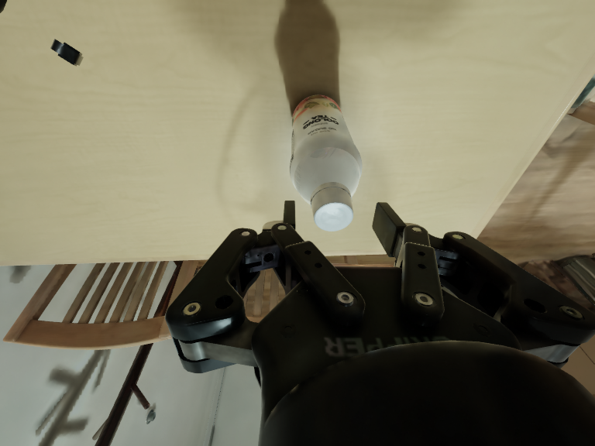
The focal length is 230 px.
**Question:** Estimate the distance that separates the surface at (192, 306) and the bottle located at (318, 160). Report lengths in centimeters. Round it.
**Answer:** 14cm

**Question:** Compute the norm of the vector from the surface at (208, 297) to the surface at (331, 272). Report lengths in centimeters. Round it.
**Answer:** 4cm

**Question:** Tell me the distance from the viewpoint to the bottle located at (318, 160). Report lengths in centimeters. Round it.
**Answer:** 18cm

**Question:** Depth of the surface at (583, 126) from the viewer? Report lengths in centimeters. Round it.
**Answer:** 108cm

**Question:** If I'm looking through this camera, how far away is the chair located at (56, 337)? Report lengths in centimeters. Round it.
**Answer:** 64cm

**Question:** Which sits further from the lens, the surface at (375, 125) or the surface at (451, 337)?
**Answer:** the surface at (375, 125)

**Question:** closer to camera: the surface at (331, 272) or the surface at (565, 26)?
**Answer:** the surface at (331, 272)

